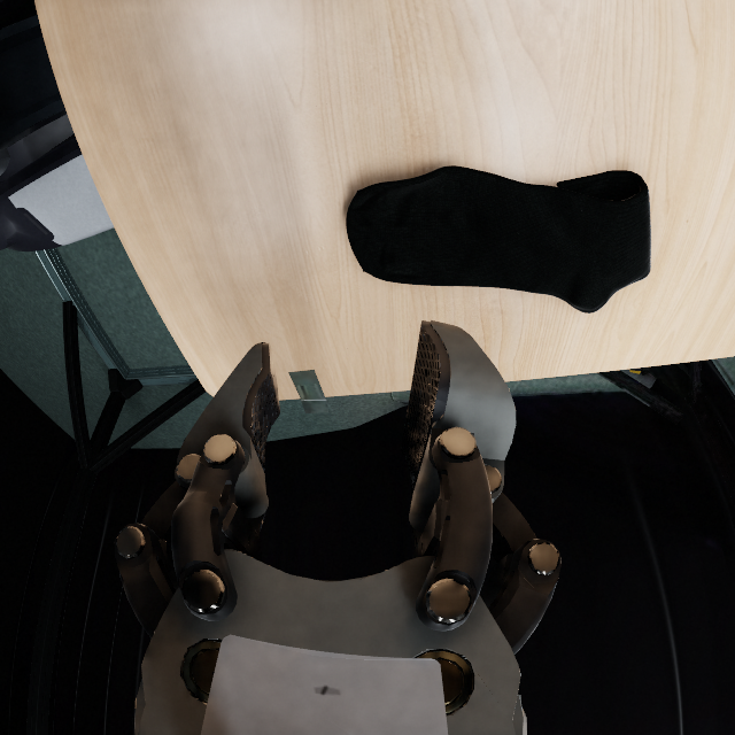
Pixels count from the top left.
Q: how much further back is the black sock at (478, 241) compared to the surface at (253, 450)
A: Around 11.6 cm.
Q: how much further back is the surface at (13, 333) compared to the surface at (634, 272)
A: Around 88.9 cm.
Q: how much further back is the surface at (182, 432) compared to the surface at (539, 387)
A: Around 22.8 cm.
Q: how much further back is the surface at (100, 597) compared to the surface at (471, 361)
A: Around 110.5 cm.
